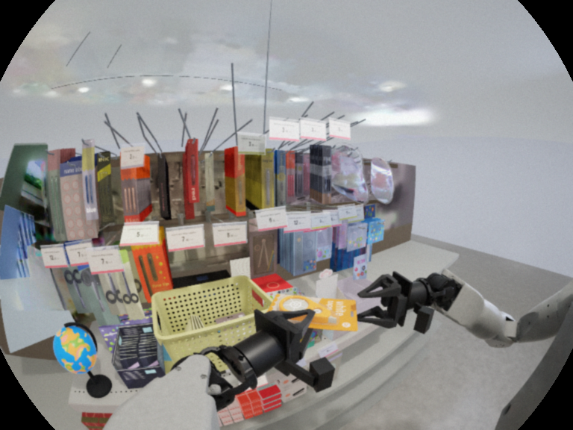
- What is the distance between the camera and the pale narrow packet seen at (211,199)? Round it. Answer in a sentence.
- The camera is separated from the pale narrow packet seen at (211,199) by 62 cm.
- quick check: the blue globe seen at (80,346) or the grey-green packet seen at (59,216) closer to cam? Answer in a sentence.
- Depth-wise, of the blue globe seen at (80,346) and the grey-green packet seen at (59,216), the nearer is the blue globe.
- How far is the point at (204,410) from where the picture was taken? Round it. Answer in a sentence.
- The range from the camera to the point at (204,410) is 13 cm.
